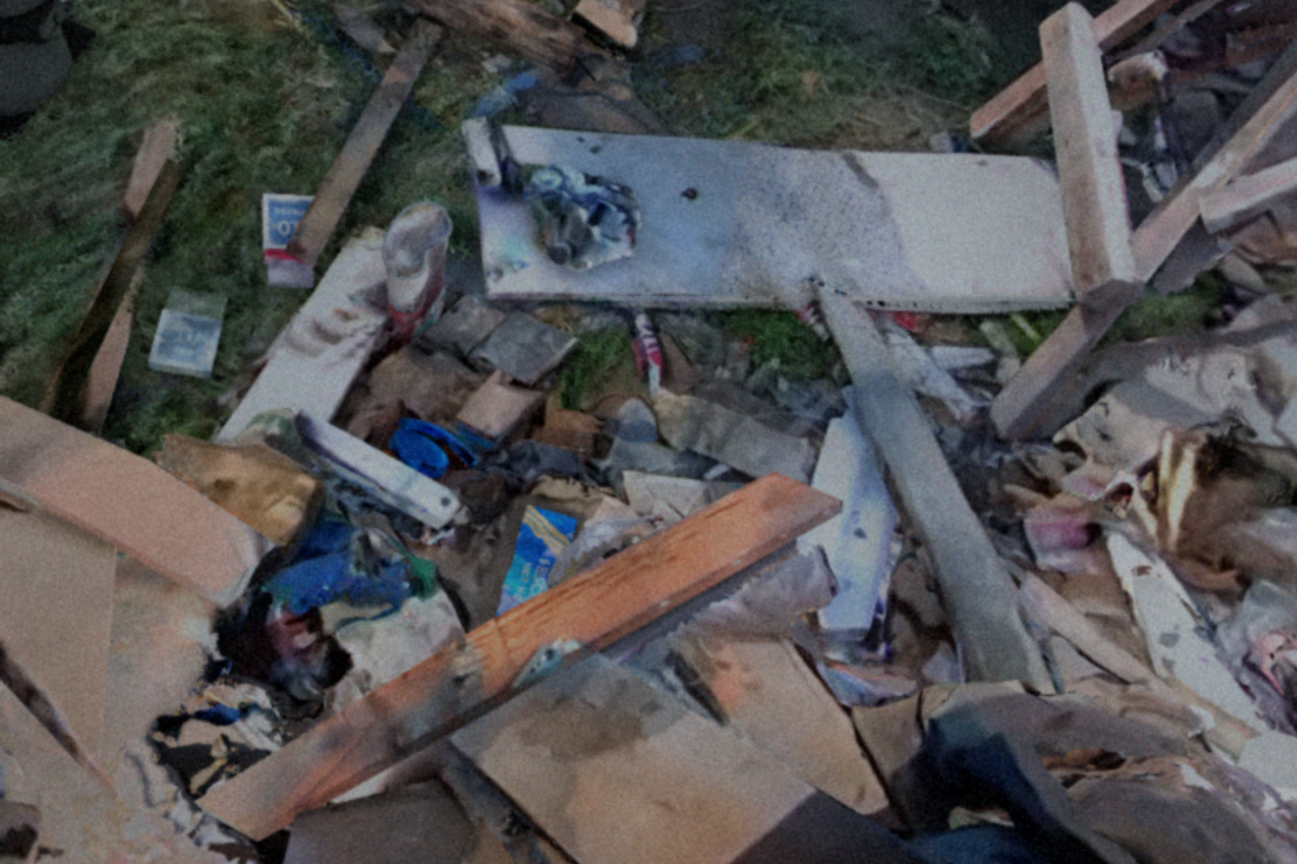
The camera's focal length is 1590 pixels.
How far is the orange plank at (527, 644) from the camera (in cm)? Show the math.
True size ≈ 50.2 cm
Edges: (217, 819), (809, 486)
Size in the image = sqrt((809 - 217)^2 + (819 - 486)^2) = 679 px
Distance from the camera = focal length * true size / size in the image = 1590 * 50.2 / 679 = 117.6 cm
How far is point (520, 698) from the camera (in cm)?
117.6
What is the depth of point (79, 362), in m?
1.436
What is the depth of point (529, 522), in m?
1.481
